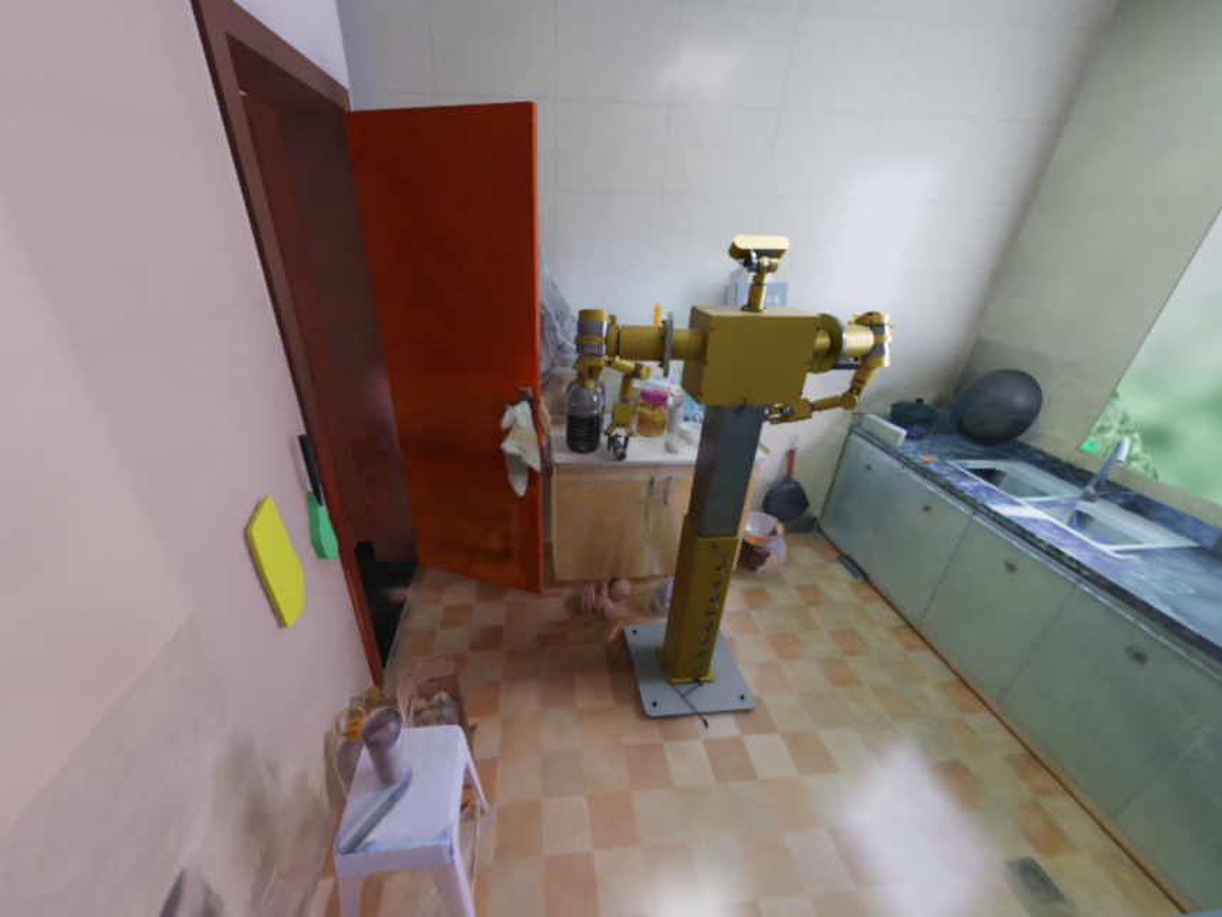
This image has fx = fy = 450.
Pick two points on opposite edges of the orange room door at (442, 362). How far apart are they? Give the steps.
True size ≈ 198.0 cm
Endpoints: (439, 106), (446, 571)
Size in the image = √((446 − 439)² + (571 − 106)²) = 465 px
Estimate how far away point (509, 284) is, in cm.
165.6
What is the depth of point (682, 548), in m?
1.694
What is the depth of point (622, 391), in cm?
192.4
